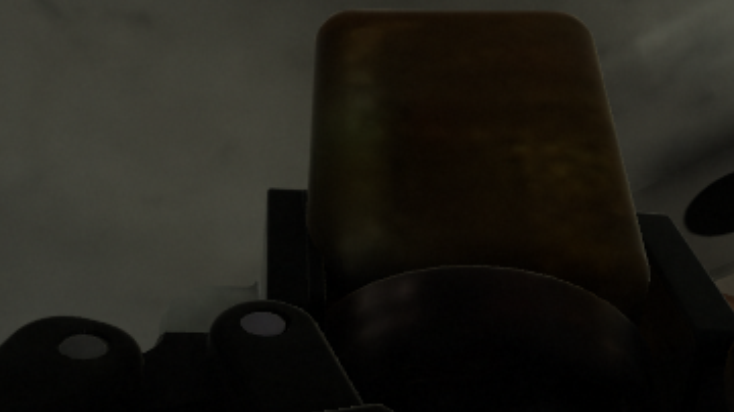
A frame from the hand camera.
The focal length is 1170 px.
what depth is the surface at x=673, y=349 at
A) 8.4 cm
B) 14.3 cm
B)
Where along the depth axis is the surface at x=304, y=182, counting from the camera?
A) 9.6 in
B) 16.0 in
A)
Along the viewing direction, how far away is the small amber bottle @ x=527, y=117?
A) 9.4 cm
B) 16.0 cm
B)
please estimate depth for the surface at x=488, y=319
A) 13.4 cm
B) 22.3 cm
A)
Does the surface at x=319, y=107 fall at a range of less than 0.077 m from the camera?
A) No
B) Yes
A)
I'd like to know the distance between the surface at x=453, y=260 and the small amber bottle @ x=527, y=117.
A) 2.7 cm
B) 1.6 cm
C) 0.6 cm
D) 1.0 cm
A)
